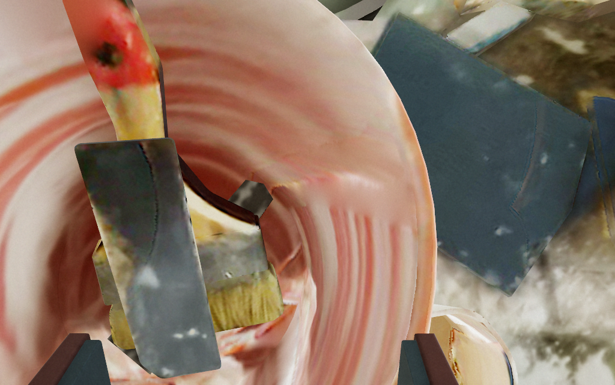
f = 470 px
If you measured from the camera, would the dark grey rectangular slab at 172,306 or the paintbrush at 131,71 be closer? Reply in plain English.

The paintbrush is closest.

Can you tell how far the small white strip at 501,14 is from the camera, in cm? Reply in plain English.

Looks like 36.3 centimeters.

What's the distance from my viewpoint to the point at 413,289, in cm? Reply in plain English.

I'd say 15.2 centimeters.

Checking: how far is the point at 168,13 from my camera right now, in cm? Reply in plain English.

Somewhere near 22.5 centimeters.

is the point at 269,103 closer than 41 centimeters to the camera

yes

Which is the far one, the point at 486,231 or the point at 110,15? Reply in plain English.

The point at 486,231 is farther.

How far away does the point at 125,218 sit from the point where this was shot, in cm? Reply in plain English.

The point at 125,218 sits about 23.9 centimeters away.

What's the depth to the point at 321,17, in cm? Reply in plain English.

Roughly 18.3 centimeters.

